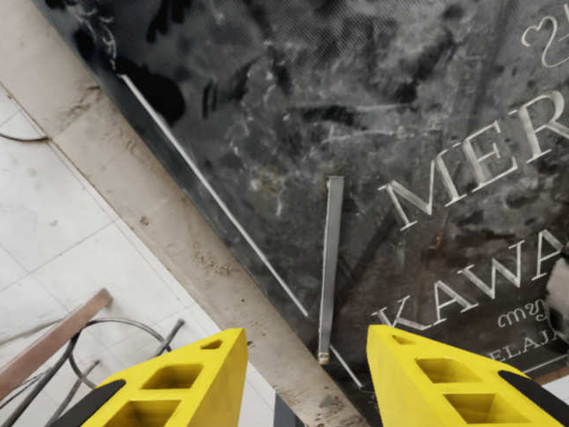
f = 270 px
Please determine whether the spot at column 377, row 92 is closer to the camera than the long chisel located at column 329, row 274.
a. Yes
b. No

a

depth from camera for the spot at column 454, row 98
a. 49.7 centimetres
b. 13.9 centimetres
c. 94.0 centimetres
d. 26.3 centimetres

b

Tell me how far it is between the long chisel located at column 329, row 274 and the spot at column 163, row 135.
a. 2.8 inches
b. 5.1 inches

b

